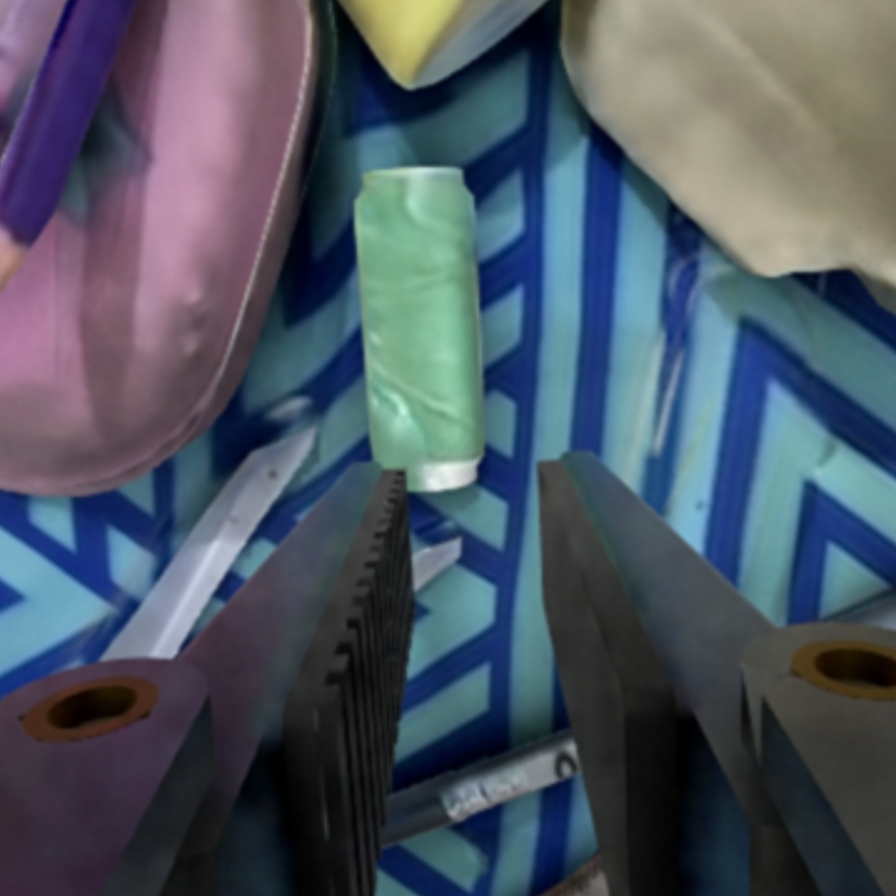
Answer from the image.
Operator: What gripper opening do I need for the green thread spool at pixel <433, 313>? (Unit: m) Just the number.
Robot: 0.021
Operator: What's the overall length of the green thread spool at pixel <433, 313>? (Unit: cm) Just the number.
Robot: 5.6
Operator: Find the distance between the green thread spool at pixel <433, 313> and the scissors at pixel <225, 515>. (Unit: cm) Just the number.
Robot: 6.3
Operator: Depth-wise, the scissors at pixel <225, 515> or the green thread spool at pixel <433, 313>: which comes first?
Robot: green thread spool
